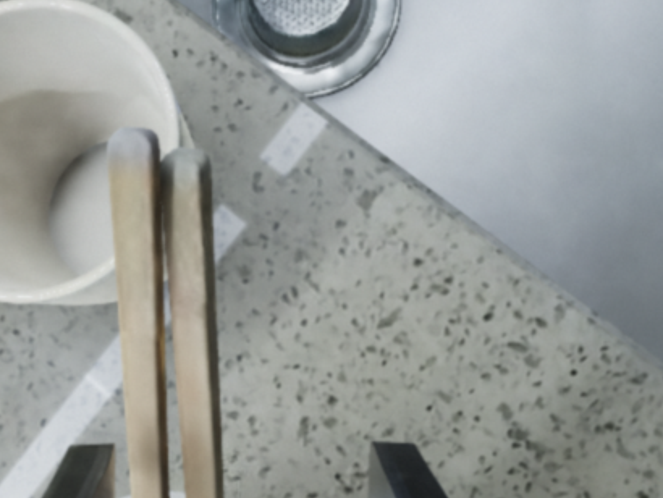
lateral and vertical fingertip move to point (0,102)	8.1 centimeters to the left; 7.4 centimeters up
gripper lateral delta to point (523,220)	16.1 centimeters to the right
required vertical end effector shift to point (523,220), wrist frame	2.2 centimeters up
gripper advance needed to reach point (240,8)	38.6 centimeters
